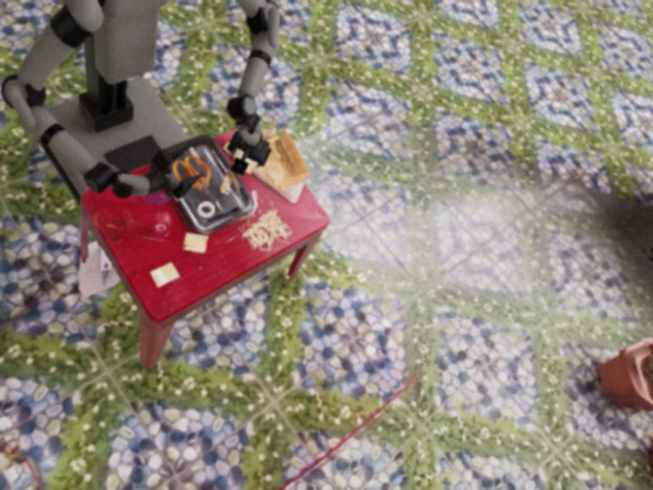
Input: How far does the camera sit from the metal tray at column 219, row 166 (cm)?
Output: 174
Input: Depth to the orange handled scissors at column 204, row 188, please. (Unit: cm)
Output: 168
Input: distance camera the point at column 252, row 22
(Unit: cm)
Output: 156
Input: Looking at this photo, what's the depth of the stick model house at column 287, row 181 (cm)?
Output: 174
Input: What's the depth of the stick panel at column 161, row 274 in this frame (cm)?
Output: 153
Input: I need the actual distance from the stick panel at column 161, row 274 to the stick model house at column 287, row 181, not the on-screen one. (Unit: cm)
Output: 49
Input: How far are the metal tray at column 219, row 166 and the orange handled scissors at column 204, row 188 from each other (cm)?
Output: 10
